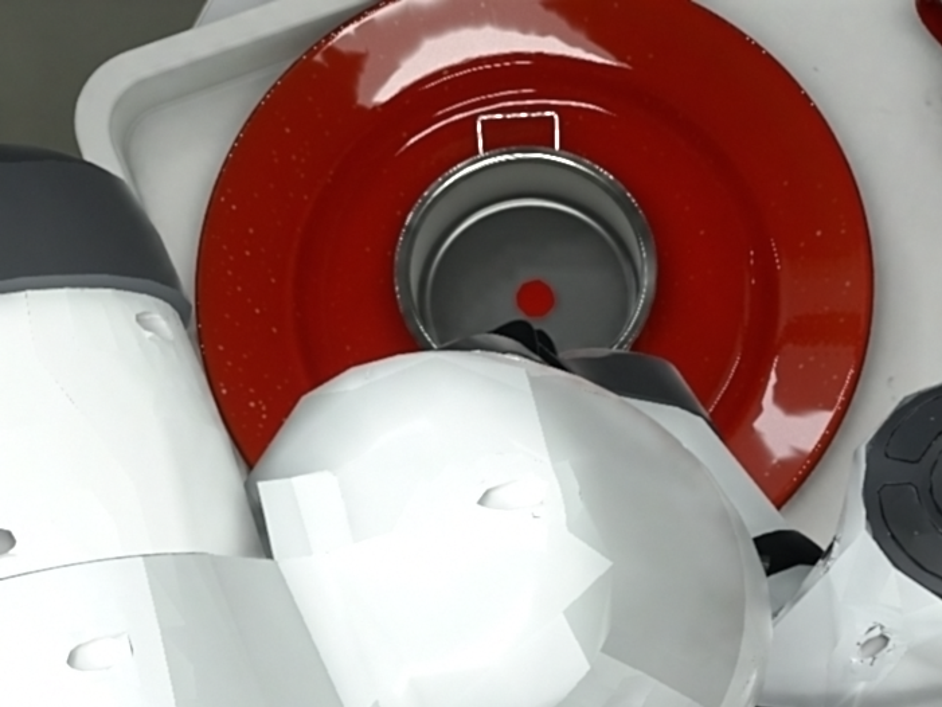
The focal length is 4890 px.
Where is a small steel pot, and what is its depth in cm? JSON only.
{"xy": [514, 198], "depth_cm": 188.2}
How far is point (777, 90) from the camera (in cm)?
187.5
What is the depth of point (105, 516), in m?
1.024
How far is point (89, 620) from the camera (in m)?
1.017
